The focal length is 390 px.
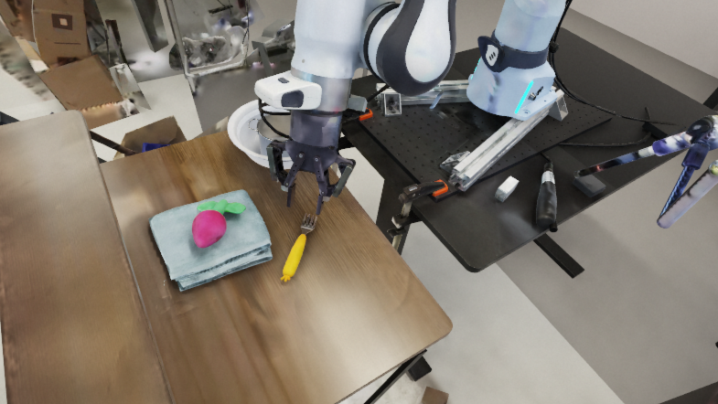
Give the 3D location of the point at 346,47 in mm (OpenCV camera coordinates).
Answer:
(-17, -199, 519)

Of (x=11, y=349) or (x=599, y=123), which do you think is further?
(x=599, y=123)

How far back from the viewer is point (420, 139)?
885mm

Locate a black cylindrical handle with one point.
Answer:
(548, 210)

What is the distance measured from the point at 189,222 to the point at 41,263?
8.94 inches

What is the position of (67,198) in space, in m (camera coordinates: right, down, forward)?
(-0.421, -0.004, 0.571)

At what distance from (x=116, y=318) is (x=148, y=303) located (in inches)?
6.25

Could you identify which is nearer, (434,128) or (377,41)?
(377,41)

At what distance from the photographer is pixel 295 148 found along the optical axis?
2.004 ft

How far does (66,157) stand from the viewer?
2.048 feet

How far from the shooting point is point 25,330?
441 mm

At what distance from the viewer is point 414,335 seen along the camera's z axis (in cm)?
62.0

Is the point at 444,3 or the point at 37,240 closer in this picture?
the point at 444,3

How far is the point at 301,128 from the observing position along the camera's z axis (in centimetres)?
56.9

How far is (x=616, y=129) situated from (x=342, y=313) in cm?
86.2

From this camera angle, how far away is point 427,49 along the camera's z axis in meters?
0.466

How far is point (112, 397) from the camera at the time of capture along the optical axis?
1.323 feet

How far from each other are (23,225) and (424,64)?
57.0cm
